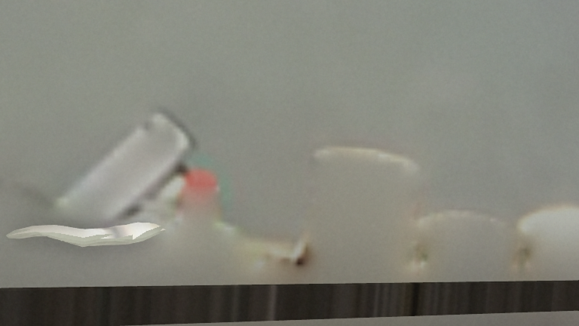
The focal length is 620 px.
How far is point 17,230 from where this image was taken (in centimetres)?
26.1

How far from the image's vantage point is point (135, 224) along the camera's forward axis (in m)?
0.276

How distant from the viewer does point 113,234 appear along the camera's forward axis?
0.867 ft

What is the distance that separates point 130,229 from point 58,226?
30 millimetres

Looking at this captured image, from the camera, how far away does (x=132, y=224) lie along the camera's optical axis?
0.907ft

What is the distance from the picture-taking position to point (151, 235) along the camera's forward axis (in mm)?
272

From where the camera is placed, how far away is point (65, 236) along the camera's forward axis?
0.845 ft

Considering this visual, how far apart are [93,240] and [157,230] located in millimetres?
28

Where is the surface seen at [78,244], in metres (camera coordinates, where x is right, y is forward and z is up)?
(-0.088, 0.259, -0.034)

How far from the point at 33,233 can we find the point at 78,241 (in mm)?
19

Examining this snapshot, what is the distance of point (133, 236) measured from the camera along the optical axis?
267 millimetres

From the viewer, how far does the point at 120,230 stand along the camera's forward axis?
0.883 ft

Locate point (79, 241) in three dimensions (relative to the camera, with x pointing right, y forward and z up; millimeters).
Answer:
(-87, 258, -33)

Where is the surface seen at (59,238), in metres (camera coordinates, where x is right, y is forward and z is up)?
(-0.095, 0.256, -0.031)

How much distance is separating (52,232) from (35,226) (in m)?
0.010

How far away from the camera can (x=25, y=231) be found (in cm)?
26.0

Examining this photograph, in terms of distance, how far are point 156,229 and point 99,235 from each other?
25mm
